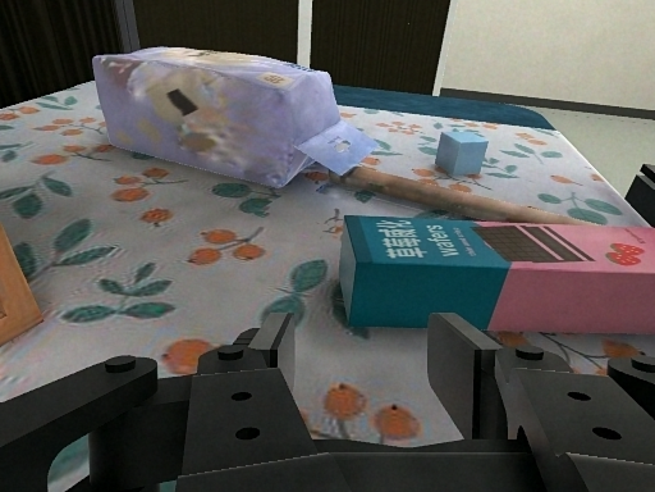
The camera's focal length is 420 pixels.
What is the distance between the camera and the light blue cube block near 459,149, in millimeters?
About 417 millimeters

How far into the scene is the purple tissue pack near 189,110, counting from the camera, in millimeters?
About 372 millimeters

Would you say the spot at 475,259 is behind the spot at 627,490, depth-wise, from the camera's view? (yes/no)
Yes

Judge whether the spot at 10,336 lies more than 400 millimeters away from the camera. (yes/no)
No

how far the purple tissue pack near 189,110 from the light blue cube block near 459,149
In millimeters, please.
About 261 millimeters

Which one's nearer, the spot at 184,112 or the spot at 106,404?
The spot at 106,404

